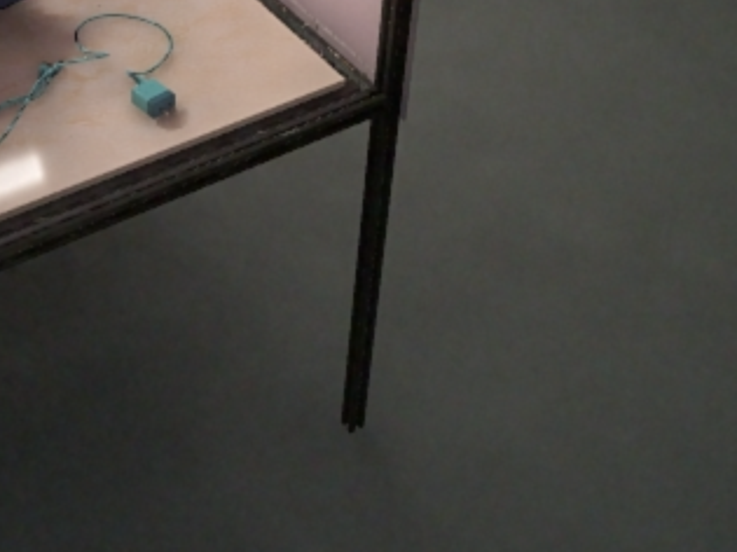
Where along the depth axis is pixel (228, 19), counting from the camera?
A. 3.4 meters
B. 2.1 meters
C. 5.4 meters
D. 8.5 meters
B
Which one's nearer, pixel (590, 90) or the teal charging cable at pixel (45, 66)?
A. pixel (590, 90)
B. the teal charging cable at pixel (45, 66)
B
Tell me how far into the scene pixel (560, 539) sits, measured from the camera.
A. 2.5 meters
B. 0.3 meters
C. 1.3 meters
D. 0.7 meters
A
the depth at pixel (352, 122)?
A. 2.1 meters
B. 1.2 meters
A
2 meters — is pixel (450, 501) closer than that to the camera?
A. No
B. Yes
A
